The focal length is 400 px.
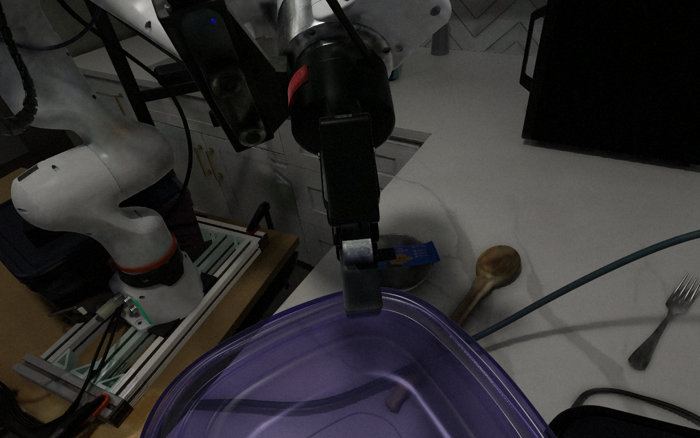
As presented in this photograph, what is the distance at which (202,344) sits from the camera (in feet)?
2.752

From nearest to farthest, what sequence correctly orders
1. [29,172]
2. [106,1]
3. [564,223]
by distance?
[106,1], [29,172], [564,223]

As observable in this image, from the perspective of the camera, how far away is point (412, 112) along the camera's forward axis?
114.5cm

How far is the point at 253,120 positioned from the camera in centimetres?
31.3

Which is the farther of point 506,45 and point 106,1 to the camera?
point 506,45

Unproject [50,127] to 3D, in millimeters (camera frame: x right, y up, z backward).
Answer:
(-460, 140, -609)

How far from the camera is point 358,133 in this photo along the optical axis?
0.678 feet

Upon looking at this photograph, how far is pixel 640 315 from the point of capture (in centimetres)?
57.3

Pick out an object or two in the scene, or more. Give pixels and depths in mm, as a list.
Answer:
- fork (643, 359): 517 mm
- long wooden spoon (491, 269): 650 mm
- blue snack bar packet (419, 251): 663 mm
- lunch box (338, 307): 230 mm

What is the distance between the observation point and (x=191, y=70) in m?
0.252

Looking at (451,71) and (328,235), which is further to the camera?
(328,235)

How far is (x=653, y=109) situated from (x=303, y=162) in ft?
3.249

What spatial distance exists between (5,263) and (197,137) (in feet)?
3.327

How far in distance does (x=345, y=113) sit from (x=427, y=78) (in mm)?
1186

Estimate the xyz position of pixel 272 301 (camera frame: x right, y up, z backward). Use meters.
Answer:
(-0.202, -0.213, -1.029)

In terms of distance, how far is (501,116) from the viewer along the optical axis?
1.073 meters

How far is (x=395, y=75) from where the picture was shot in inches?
52.59

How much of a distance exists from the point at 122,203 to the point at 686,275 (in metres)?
1.061
